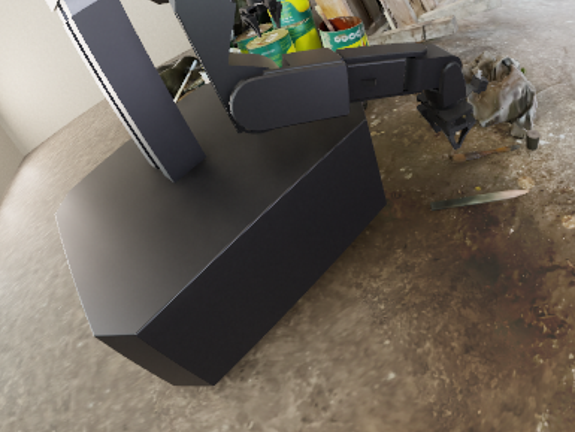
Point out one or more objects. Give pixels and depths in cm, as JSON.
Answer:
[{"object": "pointed flat strip", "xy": [480, 199], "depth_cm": 65.6}]

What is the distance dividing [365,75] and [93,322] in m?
0.548

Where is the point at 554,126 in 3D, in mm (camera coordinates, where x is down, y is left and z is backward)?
(-222, -672, -708)

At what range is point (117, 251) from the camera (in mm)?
567

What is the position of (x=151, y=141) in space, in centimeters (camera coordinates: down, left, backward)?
(-12.7, 23.7, -58.5)

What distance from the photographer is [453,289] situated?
1.843 ft

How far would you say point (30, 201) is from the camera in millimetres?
1620

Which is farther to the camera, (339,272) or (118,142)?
(118,142)

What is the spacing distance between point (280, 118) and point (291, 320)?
363mm

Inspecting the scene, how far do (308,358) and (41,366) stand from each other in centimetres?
76.4

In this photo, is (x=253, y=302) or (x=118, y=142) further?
(x=118, y=142)

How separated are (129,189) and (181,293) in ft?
1.144

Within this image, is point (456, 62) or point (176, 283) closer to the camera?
point (176, 283)

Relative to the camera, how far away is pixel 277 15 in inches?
35.67

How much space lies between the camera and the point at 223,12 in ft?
1.295

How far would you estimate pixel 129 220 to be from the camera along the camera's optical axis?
0.619 m

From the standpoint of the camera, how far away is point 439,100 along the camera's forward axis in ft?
1.813

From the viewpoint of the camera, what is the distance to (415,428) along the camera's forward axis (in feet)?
1.427
